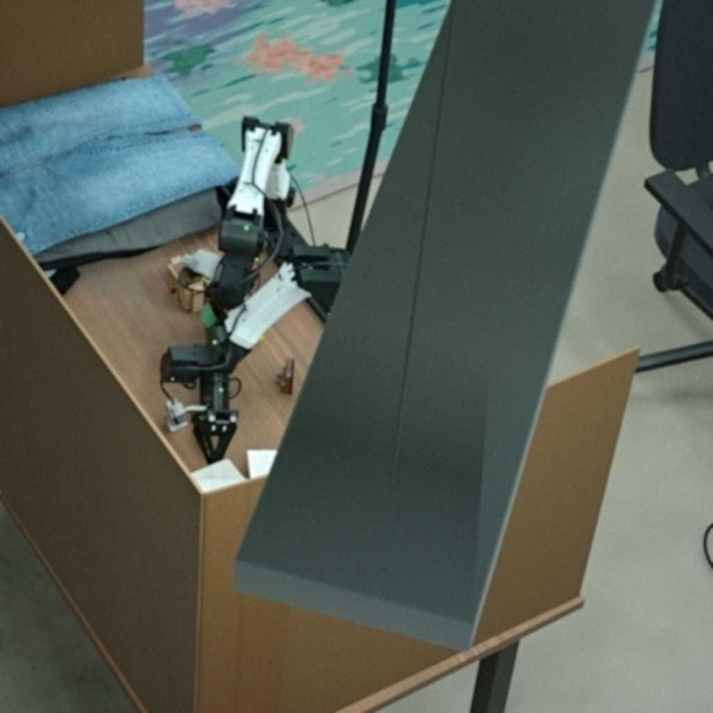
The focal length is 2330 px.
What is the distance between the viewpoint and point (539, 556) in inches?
159.70

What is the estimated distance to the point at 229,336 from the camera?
4.256m

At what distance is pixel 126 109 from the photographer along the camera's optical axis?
16.304ft

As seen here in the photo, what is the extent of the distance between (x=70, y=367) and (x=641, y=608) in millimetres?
1916

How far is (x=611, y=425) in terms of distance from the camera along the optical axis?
3863 millimetres

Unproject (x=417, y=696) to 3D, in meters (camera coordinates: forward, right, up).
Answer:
(4.956, 0.130, -0.724)

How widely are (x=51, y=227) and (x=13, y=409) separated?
75.0 cm

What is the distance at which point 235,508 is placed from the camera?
3.407m

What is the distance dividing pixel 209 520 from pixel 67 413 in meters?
0.470

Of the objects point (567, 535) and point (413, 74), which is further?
point (413, 74)

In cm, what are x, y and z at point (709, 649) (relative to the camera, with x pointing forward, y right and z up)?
(508.8, 77.2, -64.1)

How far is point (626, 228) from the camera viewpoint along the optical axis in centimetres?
592.4

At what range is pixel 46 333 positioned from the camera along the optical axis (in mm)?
3703

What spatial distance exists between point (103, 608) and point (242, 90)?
7.946 feet

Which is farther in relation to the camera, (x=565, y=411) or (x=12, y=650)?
(x=12, y=650)

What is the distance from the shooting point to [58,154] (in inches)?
190.71

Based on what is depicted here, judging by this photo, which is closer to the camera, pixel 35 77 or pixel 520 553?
pixel 520 553
